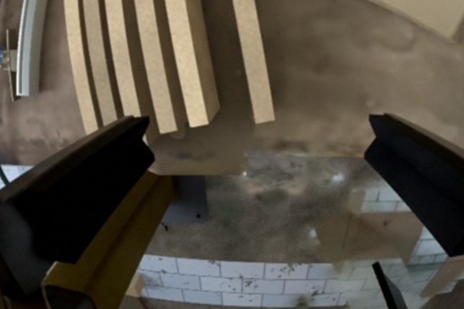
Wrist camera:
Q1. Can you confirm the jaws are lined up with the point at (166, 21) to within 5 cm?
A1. no

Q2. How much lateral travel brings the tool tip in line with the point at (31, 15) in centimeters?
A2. Laterally, the point at (31, 15) lies away from the gripper tips by 21.5 cm left.

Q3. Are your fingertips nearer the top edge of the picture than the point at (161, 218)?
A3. Yes.

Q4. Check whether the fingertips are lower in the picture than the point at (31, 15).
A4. Yes.

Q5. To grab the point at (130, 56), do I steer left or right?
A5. For alignment with the point at (130, 56), the direction of travel is left.

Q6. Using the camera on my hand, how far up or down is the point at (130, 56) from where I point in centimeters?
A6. On the wrist cam picture, the point at (130, 56) is away from where the fingers aim, vertically, by 3.8 cm up.

